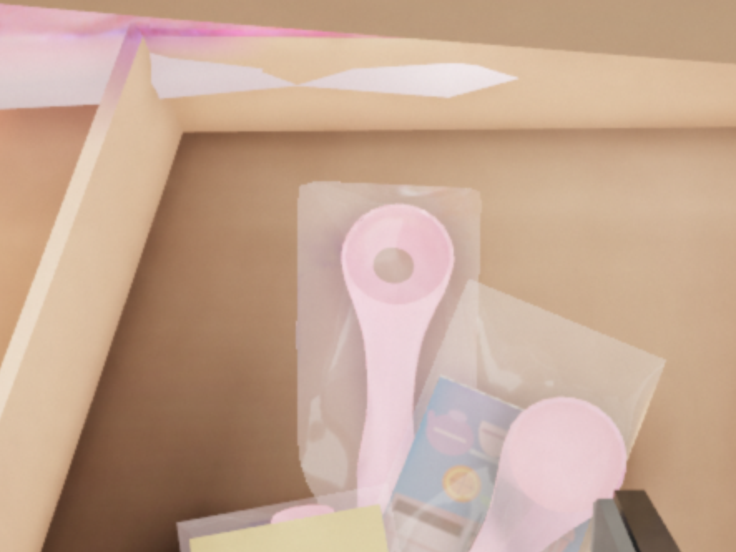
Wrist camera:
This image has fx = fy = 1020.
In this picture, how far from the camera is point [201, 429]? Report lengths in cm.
~33.1 centimeters.
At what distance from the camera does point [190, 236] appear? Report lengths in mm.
~349 millimeters.
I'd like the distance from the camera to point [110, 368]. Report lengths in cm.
~33.5 centimeters.
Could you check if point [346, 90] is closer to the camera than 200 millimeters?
No.
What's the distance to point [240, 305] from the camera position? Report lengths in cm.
~34.3 centimeters.
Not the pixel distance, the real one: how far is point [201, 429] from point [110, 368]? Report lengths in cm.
~3.7 centimeters.
